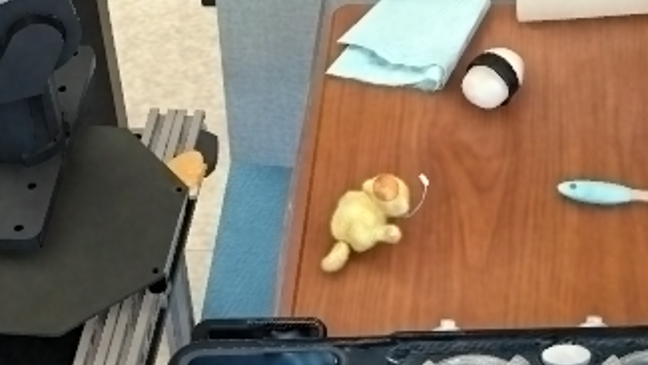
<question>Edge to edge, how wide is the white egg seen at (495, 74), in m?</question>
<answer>Roughly 0.04 meters.</answer>
